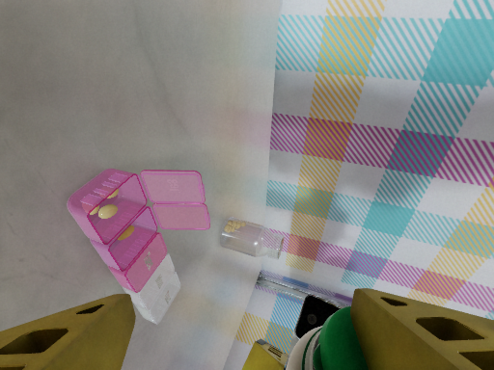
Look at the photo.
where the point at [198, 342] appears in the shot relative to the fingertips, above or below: Below.
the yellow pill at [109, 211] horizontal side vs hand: Left.
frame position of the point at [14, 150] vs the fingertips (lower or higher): Higher.
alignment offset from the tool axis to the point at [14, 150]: Left: 10.1 cm, up: 4.5 cm.
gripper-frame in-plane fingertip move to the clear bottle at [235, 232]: Left: 0.8 cm, down: 13.4 cm.
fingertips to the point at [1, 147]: Left: 10.2 cm, up: 4.7 cm, forward: 4.0 cm.
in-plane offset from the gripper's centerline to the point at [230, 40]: Left: 1.0 cm, up: 12.0 cm.
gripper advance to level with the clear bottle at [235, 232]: 25.7 cm.
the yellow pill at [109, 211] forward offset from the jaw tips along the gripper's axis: 7.3 cm.
